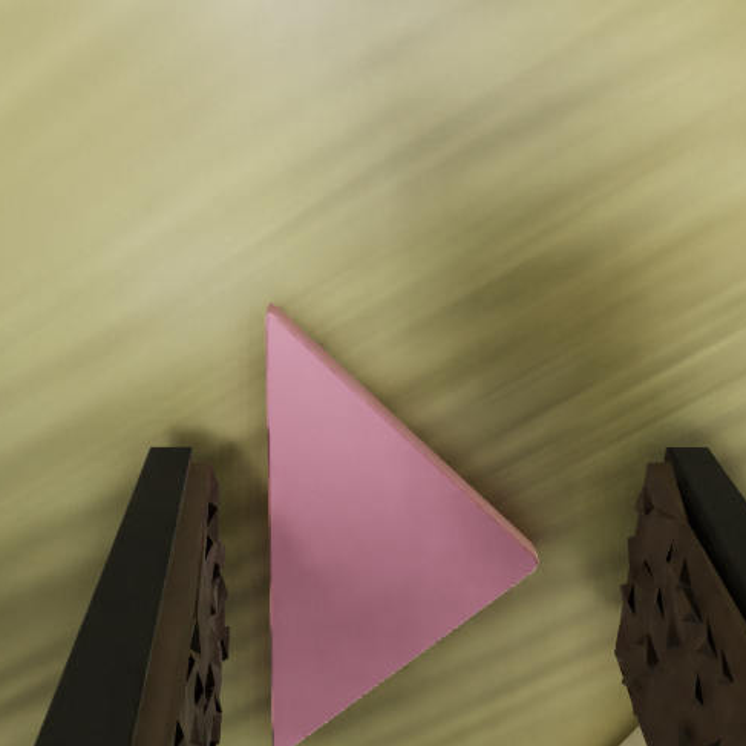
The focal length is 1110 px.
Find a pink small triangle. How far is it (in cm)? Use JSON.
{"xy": [376, 487], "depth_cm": 11.4}
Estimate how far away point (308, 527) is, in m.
0.117
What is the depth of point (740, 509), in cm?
9.9
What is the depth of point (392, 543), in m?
0.118
